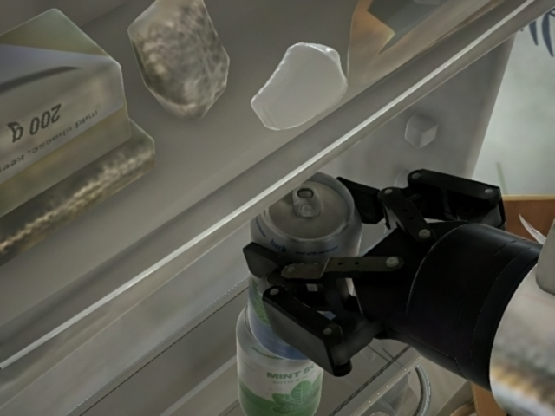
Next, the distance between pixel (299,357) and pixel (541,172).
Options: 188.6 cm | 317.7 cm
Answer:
188.6 cm
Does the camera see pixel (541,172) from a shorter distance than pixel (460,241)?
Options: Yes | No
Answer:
No
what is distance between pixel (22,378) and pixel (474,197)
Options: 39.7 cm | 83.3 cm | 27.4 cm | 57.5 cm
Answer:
27.4 cm
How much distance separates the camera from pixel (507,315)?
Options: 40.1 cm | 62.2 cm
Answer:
40.1 cm
